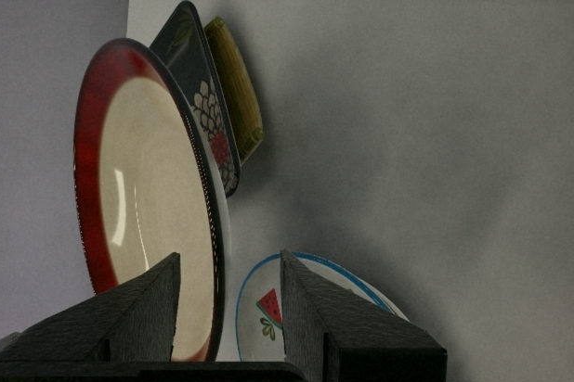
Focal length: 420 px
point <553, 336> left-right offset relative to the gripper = 16.9 centimeters to the right
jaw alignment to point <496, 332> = 15.3 centimeters to the right, 5.6 centimeters down
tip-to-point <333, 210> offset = 7.5 centimeters to the right, 0.1 centimeters up, 18.2 centimeters forward
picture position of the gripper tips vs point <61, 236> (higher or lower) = lower
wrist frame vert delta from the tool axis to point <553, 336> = 4.8 centimeters down
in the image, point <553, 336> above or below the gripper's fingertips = below
